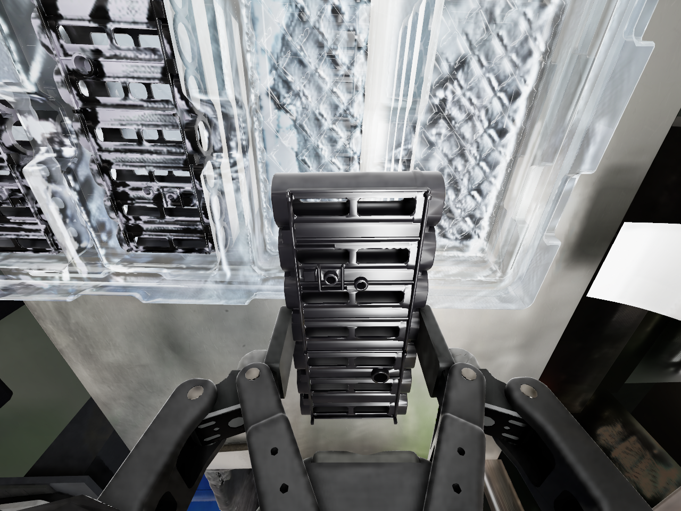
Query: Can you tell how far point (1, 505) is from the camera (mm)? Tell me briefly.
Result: The distance between the lens and point (1, 505) is 551 mm.
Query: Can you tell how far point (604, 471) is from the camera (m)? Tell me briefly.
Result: Seen from the camera, point (604, 471) lies at a depth of 0.073 m.
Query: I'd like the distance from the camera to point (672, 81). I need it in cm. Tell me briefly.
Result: In camera coordinates, point (672, 81) has a depth of 24.1 cm.
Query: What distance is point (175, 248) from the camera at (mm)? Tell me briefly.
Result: The z-distance from the camera to point (175, 248) is 181 mm.
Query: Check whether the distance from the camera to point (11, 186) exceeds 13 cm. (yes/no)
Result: Yes
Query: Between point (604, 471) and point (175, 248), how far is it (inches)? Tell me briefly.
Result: The Euclidean distance from point (175, 248) to point (604, 471) measures 8.6 in.
